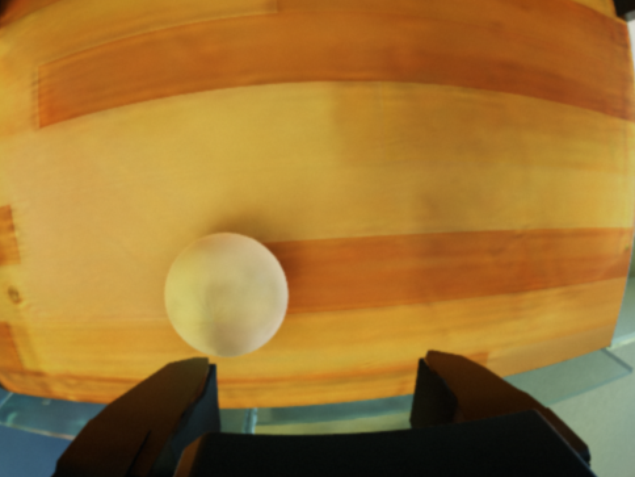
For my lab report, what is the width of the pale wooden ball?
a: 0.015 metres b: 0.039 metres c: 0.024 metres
b
